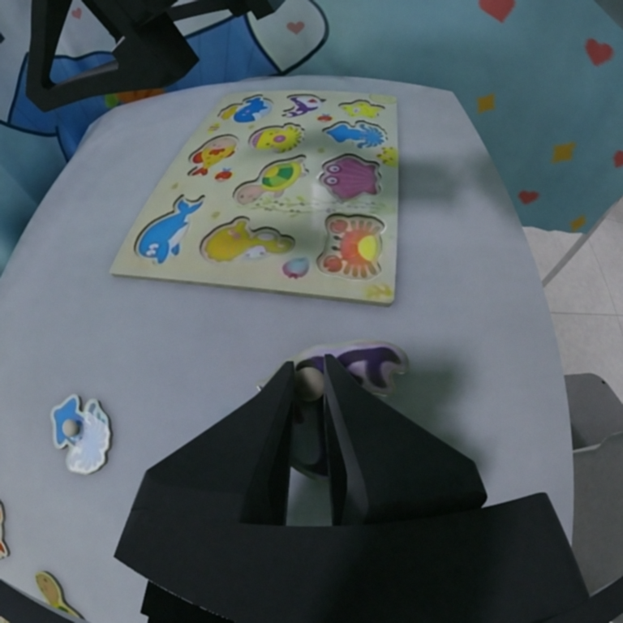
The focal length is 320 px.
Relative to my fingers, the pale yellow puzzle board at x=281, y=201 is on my left.
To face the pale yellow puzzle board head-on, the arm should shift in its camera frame up.
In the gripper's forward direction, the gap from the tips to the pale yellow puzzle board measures 16.5 cm.
